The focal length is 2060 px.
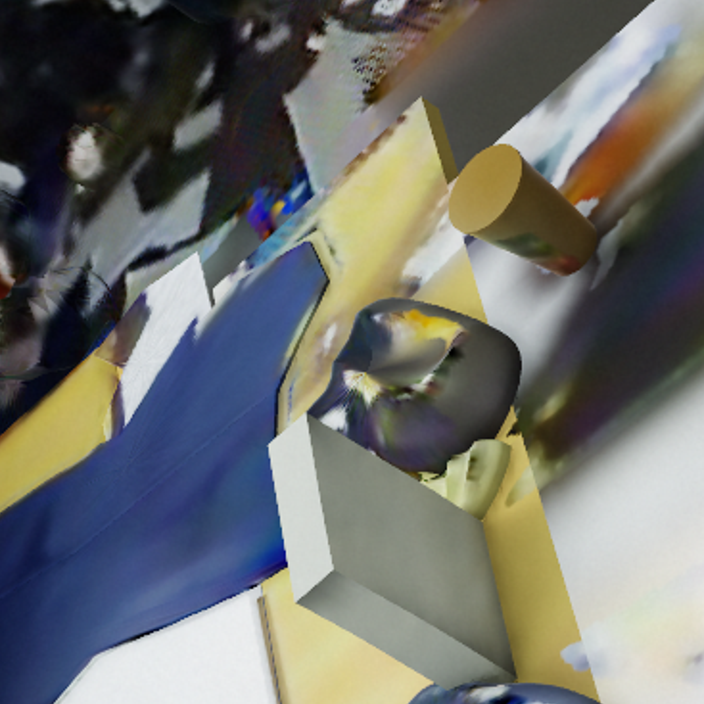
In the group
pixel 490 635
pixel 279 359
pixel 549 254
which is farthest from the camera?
pixel 279 359

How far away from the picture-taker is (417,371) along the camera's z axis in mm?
2036

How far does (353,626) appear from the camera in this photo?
1.741 m

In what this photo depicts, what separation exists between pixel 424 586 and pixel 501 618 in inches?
4.37

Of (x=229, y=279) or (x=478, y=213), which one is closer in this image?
(x=478, y=213)

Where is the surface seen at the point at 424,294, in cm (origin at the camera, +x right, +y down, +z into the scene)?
(7.7, -6.1, 217.0)

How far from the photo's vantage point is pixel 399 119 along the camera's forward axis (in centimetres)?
234.7

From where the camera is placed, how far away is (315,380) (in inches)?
88.57

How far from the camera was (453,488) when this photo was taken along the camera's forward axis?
6.417 feet

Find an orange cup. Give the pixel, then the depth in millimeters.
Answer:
(557, 244), 1962 millimeters

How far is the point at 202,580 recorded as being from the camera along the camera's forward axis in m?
2.233

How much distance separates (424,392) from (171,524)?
0.461 m

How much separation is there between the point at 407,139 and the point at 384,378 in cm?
39.0

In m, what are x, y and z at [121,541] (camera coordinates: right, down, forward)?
(-0.267, 0.220, 2.385)

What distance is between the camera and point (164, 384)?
246.4cm

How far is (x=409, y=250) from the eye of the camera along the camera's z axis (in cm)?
222.4

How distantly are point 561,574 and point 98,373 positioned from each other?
0.936 meters

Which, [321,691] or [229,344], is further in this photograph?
[229,344]
